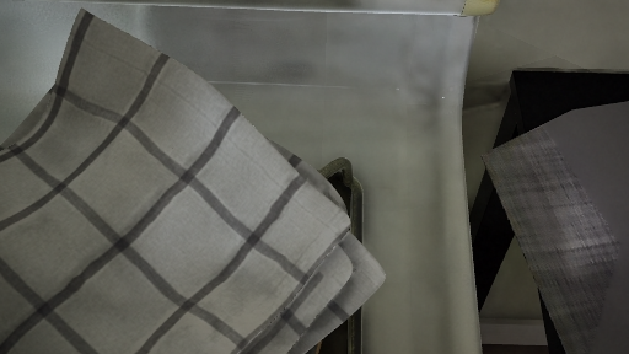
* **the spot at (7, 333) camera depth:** 0.268m
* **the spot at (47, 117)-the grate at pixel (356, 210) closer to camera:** the spot at (47, 117)
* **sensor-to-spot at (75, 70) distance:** 0.317m
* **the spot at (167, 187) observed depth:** 0.295m
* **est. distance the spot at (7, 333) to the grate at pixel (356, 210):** 0.279m
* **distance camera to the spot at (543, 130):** 0.776m
